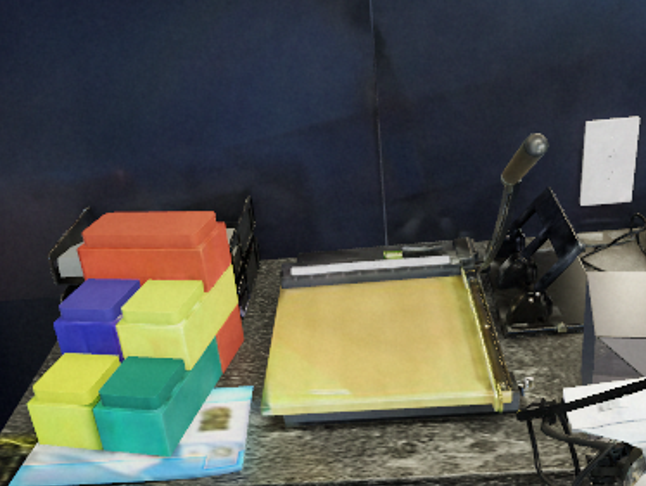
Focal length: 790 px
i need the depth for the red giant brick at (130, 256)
The estimated depth of the red giant brick at (130, 256) from the camera is 110cm.
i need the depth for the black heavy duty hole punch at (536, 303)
The estimated depth of the black heavy duty hole punch at (536, 303) from the camera is 114cm.
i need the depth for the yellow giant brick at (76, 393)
The estimated depth of the yellow giant brick at (76, 393) from the camera is 97cm.
